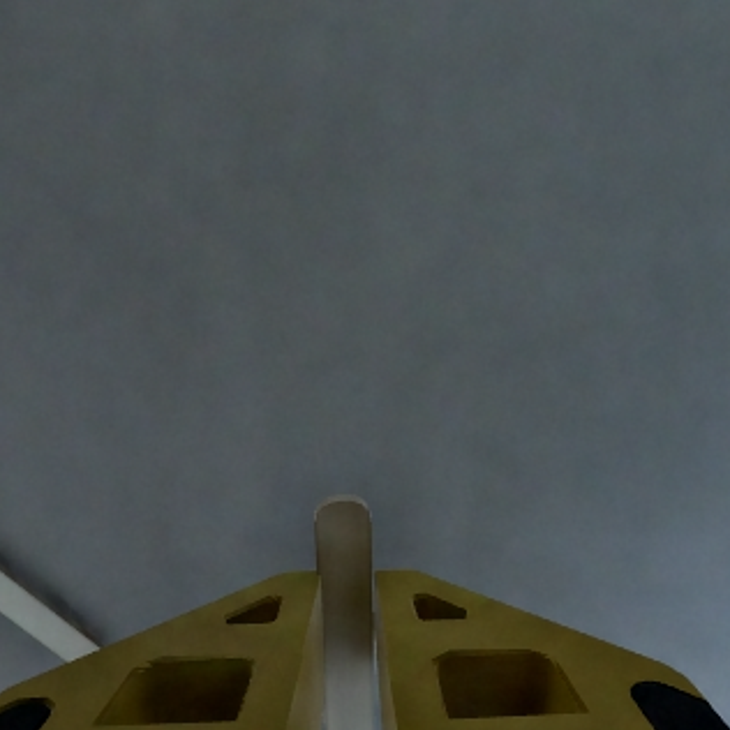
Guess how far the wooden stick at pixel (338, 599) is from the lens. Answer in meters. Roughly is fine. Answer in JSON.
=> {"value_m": 0.09}
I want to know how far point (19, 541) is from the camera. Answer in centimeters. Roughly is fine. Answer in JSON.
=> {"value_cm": 12}
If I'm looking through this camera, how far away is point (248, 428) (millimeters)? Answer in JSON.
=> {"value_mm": 109}
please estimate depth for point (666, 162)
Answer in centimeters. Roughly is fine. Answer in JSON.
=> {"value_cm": 9}
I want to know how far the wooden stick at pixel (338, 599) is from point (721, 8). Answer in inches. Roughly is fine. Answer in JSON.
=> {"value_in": 3}
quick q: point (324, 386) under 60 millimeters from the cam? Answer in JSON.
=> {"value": false}
